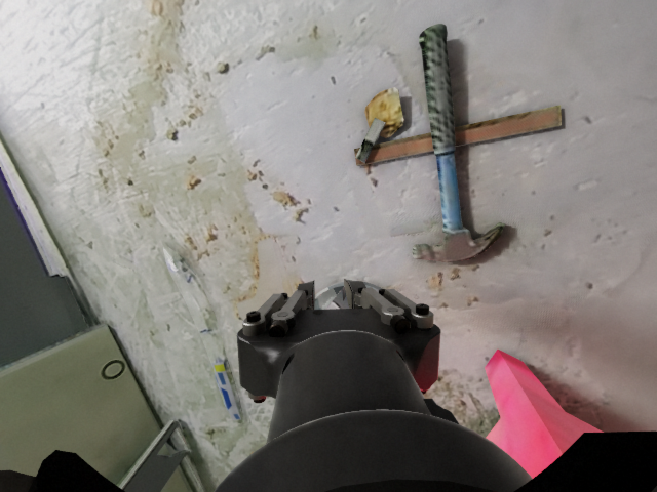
### The yellow scrap seen at [381, 106]: more than 20 centimetres from the lens or not?
(A) Yes (B) No
A

### Judging from the image, how far is the point at [482, 244] from the point at [568, 426]?
(A) 19.4 centimetres (B) 82.8 centimetres (C) 40.1 centimetres (D) 9.4 centimetres
A

### Judging from the image, how far is the yellow scrap seen at [381, 106] from the brown thin wood strip seen at [519, 127]?
(A) 31.5 centimetres (B) 4.5 centimetres (C) 8.6 centimetres (D) 16.5 centimetres
D

### Tell me how far into the scene the long clear plastic wrapper seen at [186, 283] sits, measured from the camera.
(A) 72.8 centimetres (B) 48.2 centimetres (C) 31.9 centimetres
B

### Camera distance of the point at [344, 424]?
(A) 16.7 centimetres (B) 33.7 centimetres (C) 8.3 centimetres (D) 4.1 centimetres
D

